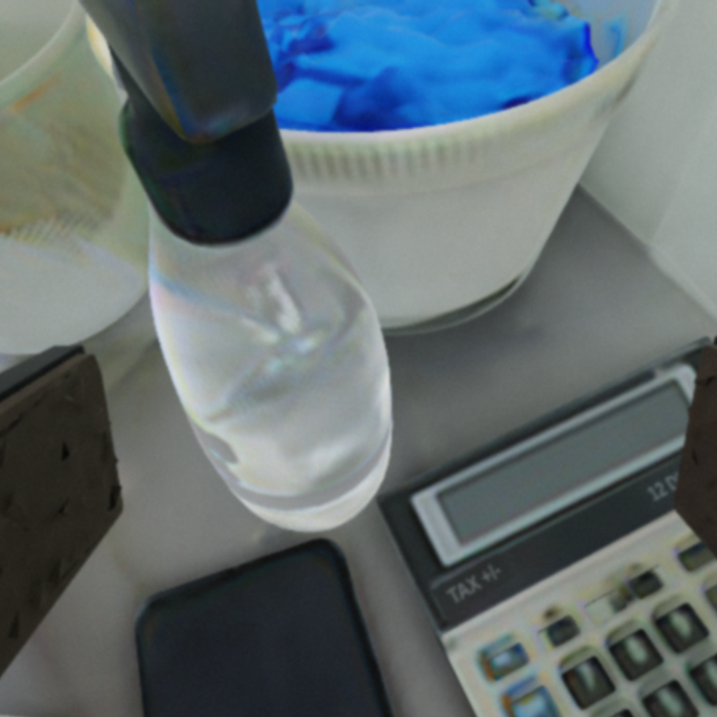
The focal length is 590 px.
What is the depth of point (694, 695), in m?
0.188
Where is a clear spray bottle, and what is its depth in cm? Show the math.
Pixel: (308, 450)
Edges: (171, 377), (378, 325)
Apparent span = sqrt((378 - 171)**2 + (377 - 325)**2) = 213 px
Real span ~ 5.9 cm
Distance = focal length * real span / apparent span = 590 * 5.9 / 213 = 16.3 cm
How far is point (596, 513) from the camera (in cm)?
21.5
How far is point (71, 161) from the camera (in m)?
0.229
